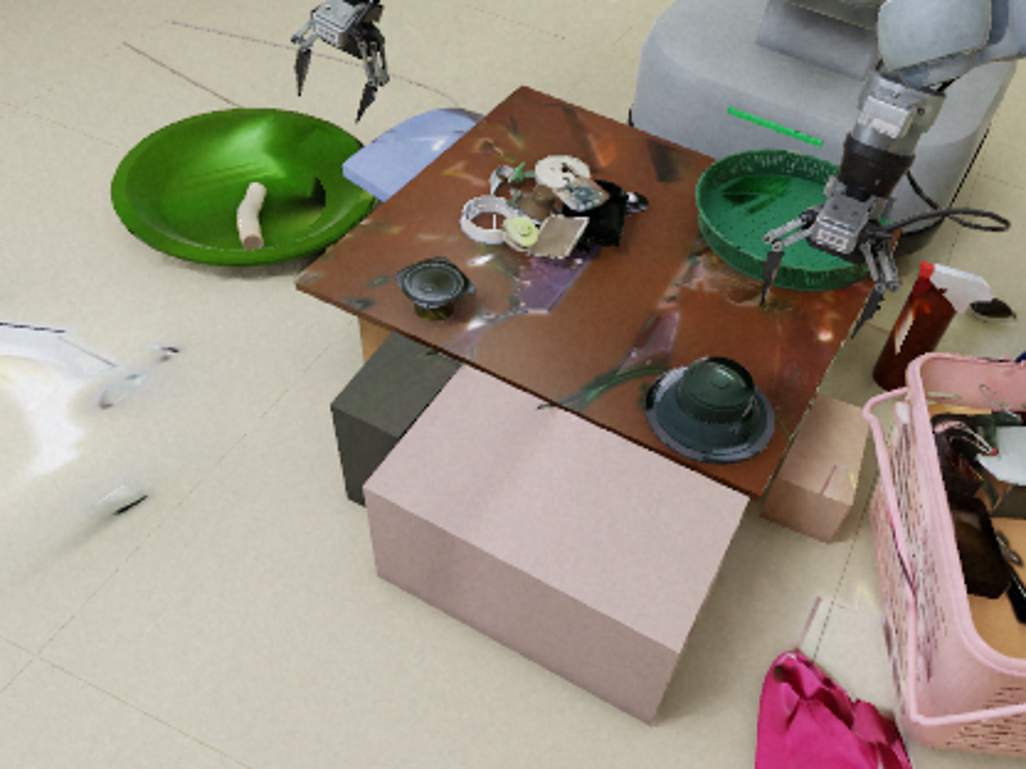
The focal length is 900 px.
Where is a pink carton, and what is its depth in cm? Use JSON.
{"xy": [644, 550], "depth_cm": 95.3}
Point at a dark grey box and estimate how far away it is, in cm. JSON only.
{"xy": [393, 380], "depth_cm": 106.4}
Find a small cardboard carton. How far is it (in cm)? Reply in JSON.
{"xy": [812, 506], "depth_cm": 116.6}
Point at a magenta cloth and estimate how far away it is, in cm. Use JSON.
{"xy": [822, 757], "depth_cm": 98.5}
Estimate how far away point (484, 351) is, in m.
1.104
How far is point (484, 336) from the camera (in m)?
1.120
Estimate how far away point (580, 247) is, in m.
1.206
